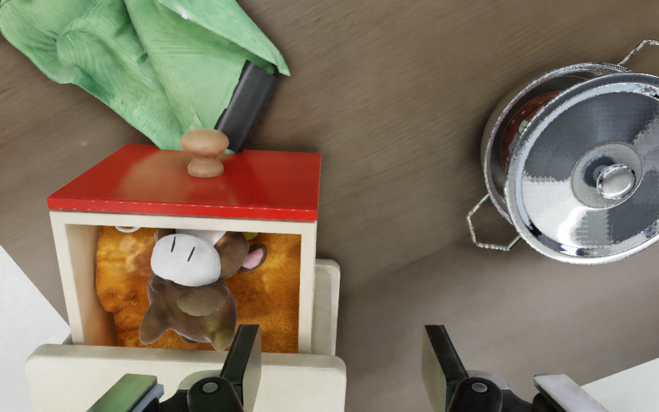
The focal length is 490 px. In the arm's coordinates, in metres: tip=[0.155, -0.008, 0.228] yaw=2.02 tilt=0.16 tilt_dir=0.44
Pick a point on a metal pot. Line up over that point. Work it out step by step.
Metal pot: pixel (492, 138)
Going straight down, the gripper lands at: (336, 203)
Offset right in the picture: about 0.085 m
Offset up in the picture: about 0.049 m
Picture right, in the arm's axes = (cos(yaw), sin(yaw)) = (cos(2.02), sin(2.02)) = (-0.434, 0.901)
Picture up, in the arm's axes = (-sin(yaw), cos(yaw)) = (-0.901, -0.434)
Move = offset right * picture right + offset up * picture up = 0.085 * (-0.434, 0.901) + 0.049 * (-0.901, -0.434) = (-0.081, 0.055) m
Goal = tip + move = (0.155, -0.008) + (-0.081, 0.055) = (0.074, 0.047) m
Length of the move = sqrt((-0.081)^2 + 0.055^2) = 0.098 m
Lined up already (within 0.02 m)? 0.098 >= 0.02, so no
